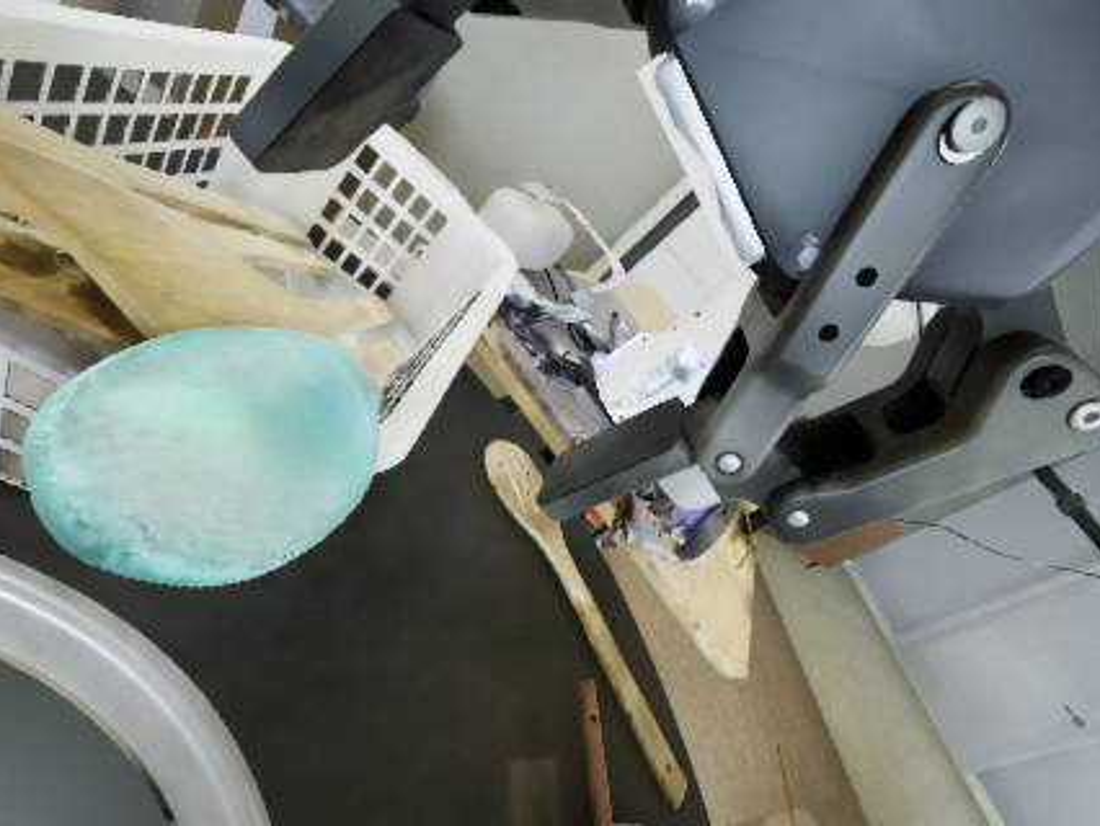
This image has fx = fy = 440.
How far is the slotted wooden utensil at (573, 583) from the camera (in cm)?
33.7
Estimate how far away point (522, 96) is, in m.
1.414
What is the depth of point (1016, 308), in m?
0.073
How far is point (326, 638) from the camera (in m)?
0.217
